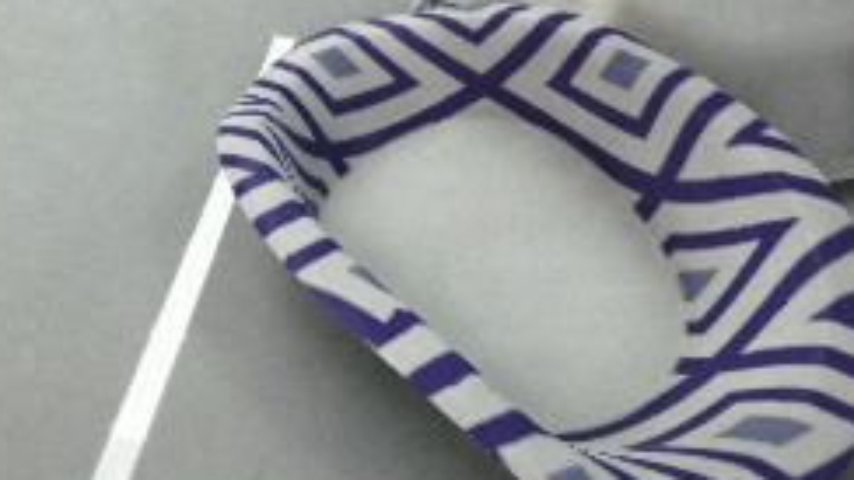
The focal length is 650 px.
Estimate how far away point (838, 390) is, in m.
0.129
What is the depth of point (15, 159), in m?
0.208
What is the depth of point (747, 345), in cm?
14.8
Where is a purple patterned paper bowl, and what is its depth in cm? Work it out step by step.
Location: (544, 320)
Endpoints: (338, 28), (839, 476)
Apparent size = √((839 - 338)² + (476 - 28)²) = 672 px
True size ≈ 16.9 cm
Distance = focal length × true size / apparent size = 650 × 16.9 / 672 = 16.3 cm
